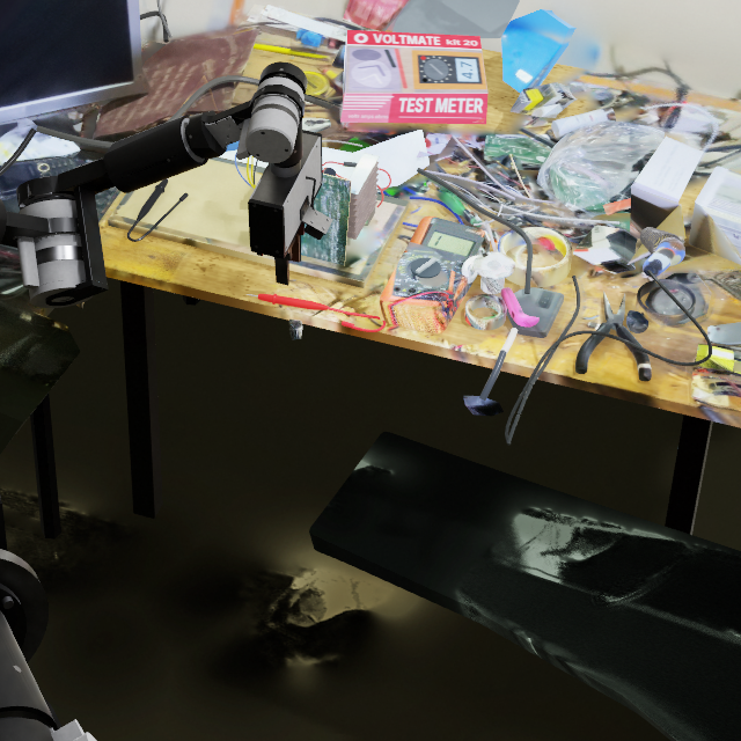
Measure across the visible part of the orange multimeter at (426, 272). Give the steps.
Physical span ~ 9.6 cm
Endpoints: (400, 258), (466, 293)
Span in pixels = sqrt((466 - 400)**2 + (293 - 258)**2) = 75 px
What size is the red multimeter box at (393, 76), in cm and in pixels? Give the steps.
Physical span ~ 19.7 cm
Endpoints: (343, 76), (486, 78)
Span in pixels = sqrt((486 - 343)**2 + (78 - 76)**2) = 143 px
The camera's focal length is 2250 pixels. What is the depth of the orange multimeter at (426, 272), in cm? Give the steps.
Distance = focal length * physical span / span in pixels = 2250 * 9.6 / 75 = 288.0 cm
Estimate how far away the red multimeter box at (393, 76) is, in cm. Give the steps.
Distance = focal length * physical span / span in pixels = 2250 * 19.7 / 143 = 310.0 cm
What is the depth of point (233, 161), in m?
3.077
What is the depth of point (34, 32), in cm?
316.0
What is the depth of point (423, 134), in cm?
306.4
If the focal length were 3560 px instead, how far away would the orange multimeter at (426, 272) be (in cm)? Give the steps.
Distance = focal length * physical span / span in pixels = 3560 * 9.6 / 75 = 455.7 cm
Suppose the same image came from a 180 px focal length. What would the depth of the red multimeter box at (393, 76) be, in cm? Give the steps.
Distance = focal length * physical span / span in pixels = 180 * 19.7 / 143 = 24.8 cm
